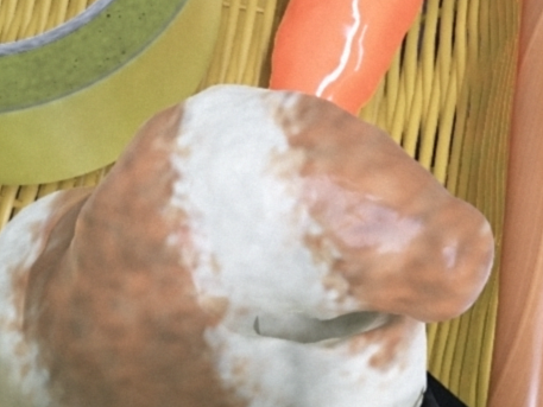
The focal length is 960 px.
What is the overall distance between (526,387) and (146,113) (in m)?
0.113

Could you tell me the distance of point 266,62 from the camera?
0.268 metres

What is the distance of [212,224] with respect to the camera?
0.088m

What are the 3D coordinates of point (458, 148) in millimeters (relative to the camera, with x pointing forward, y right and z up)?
(236, 45, 13)

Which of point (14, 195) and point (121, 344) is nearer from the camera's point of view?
point (121, 344)

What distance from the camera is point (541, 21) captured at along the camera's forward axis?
209 millimetres

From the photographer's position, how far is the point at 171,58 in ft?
0.753

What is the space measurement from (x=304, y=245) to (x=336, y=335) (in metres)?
0.016

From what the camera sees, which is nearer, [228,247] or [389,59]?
[228,247]

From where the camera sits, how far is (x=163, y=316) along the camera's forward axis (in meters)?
0.088

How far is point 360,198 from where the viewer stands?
0.289 feet

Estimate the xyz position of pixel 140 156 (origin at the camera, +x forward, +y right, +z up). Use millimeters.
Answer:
(92, -13, 5)

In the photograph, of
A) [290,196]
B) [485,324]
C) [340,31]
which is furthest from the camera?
[340,31]

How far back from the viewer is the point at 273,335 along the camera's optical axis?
93mm

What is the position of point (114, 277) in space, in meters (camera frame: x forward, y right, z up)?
(0.091, -0.015, -0.007)

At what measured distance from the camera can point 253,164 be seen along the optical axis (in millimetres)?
88

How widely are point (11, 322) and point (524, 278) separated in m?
0.118

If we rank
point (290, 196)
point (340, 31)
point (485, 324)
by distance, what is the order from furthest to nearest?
point (340, 31) → point (485, 324) → point (290, 196)

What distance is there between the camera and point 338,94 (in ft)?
0.774

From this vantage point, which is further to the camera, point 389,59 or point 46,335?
point 389,59

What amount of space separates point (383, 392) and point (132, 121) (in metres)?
0.157

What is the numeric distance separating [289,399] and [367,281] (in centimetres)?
1.3

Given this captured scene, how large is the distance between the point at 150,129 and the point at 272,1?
7.22 inches
